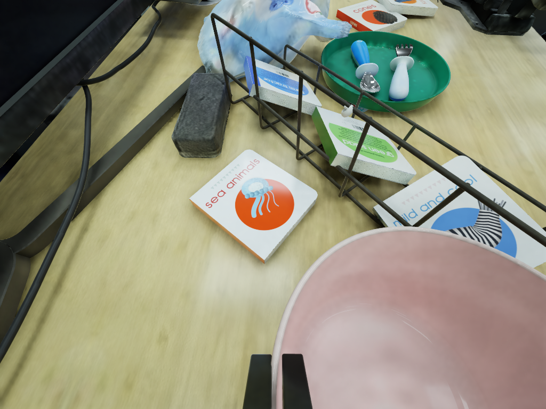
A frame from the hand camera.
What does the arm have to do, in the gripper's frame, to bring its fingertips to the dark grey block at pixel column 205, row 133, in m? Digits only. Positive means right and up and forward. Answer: (-0.076, +0.151, +0.165)
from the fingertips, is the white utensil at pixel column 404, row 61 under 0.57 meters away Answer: yes
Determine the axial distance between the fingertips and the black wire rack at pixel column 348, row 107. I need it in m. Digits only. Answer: 0.066
